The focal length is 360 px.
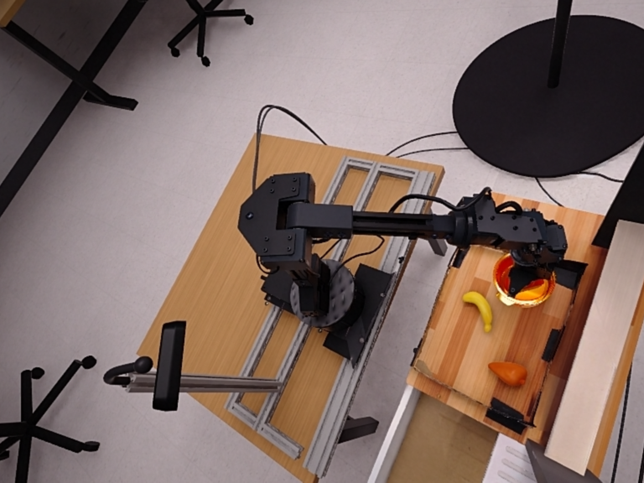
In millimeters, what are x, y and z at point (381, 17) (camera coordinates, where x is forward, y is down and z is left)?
(1778, -1108, -299)

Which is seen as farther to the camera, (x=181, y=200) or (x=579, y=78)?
(x=181, y=200)

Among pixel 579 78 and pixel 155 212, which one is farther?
pixel 155 212

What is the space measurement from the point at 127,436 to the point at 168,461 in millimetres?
247

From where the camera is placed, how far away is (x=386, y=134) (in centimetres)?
150.6

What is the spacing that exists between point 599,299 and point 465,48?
1.396 metres

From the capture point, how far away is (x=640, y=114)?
106.6cm

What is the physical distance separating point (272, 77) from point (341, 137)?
66.4cm

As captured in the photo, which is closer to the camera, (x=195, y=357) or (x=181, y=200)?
(x=195, y=357)

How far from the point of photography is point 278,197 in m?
0.385

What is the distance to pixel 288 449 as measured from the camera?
673mm

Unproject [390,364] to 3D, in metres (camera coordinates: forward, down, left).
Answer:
(1.165, 0.397, -0.223)

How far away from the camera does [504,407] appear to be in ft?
1.801

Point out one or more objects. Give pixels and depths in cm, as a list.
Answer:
- yellow banana (486,316): 59.3 cm
- orange carrot (516,371): 53.1 cm

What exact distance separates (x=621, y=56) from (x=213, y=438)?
193.5cm

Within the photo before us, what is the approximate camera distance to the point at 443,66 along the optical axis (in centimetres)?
150.4

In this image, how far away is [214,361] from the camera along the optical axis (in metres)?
0.836

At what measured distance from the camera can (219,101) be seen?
210.7 centimetres
